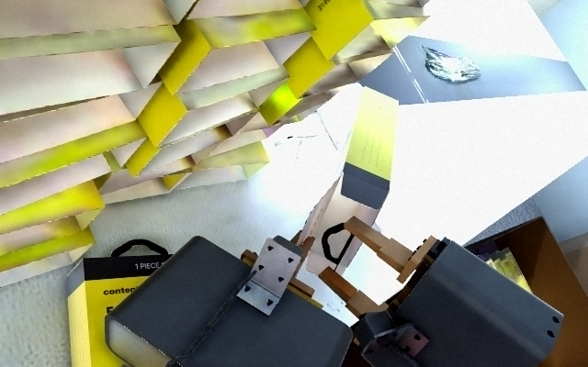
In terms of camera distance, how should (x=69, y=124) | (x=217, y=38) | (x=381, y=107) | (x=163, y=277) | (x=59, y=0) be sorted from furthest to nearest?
(x=381, y=107)
(x=163, y=277)
(x=69, y=124)
(x=217, y=38)
(x=59, y=0)

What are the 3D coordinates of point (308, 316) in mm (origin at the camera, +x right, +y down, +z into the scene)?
(10, 92, 305)

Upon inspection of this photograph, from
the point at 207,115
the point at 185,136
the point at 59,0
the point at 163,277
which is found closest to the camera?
the point at 59,0

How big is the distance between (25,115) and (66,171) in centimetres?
9.9

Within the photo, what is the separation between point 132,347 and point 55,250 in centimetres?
9.7

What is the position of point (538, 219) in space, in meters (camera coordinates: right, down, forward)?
(0.803, 0.119, 1.447)

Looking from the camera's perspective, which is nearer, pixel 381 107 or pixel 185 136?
pixel 185 136

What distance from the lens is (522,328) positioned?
11.20 inches

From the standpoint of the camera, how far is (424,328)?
330 mm

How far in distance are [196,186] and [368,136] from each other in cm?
19.0

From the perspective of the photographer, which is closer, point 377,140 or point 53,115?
point 53,115

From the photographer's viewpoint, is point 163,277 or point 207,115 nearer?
point 163,277

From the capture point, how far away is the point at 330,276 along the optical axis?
0.404 metres

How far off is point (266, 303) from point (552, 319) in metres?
0.192

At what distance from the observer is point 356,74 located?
43.4cm

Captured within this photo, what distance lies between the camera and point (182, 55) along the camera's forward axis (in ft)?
0.833

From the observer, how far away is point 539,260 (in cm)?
145.6

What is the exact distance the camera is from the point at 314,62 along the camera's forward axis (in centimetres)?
33.5

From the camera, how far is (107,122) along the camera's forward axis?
28.5 cm

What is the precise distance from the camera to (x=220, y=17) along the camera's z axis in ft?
0.845

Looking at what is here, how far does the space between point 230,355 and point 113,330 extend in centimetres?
7.7

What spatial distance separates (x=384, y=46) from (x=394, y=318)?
235 millimetres

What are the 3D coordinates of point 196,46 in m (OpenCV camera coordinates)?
(-0.055, -0.077, 0.247)
